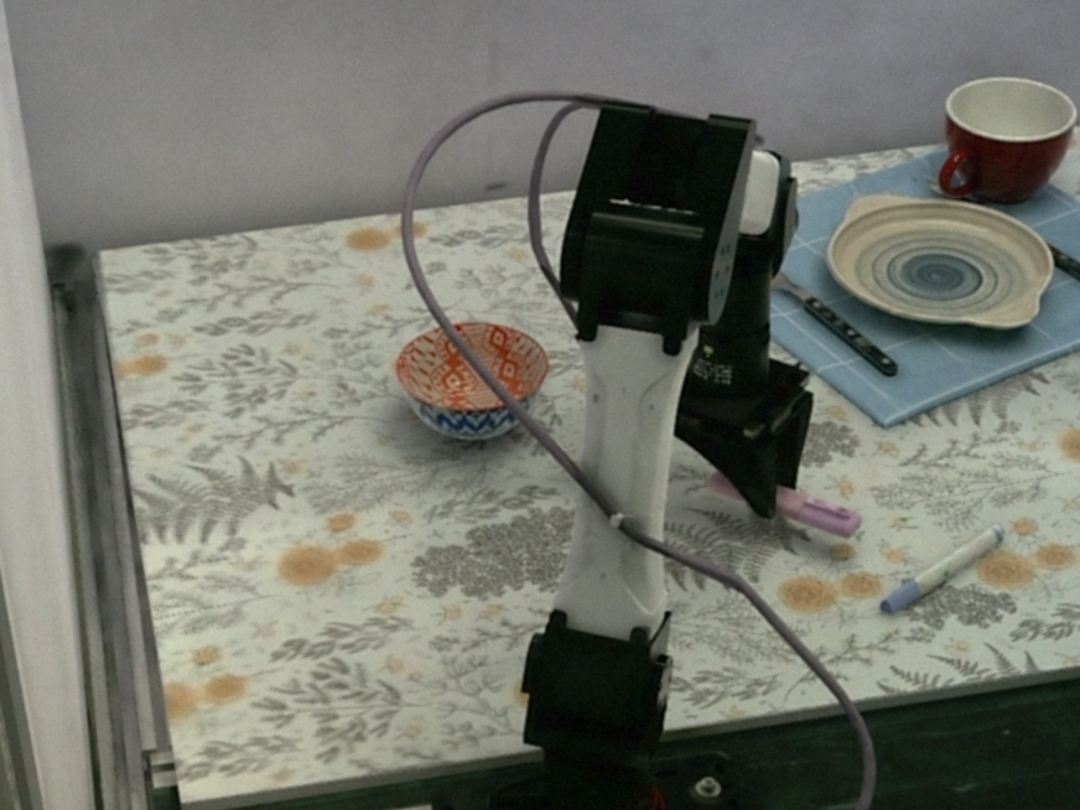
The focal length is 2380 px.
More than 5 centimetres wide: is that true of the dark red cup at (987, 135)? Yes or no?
yes
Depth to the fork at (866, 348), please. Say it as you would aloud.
one hundred ninety-three centimetres
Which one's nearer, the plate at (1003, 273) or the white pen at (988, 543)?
the white pen
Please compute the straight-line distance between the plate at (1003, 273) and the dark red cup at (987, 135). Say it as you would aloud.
thirteen centimetres
